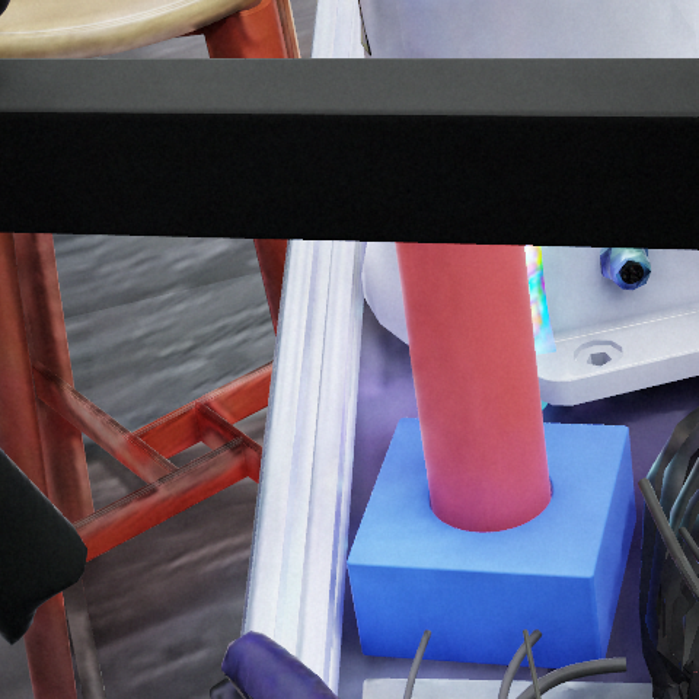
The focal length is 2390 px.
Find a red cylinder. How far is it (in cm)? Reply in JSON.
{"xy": [488, 453], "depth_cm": 70.8}
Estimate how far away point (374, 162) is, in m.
0.382
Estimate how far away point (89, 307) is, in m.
2.635
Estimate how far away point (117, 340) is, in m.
2.567
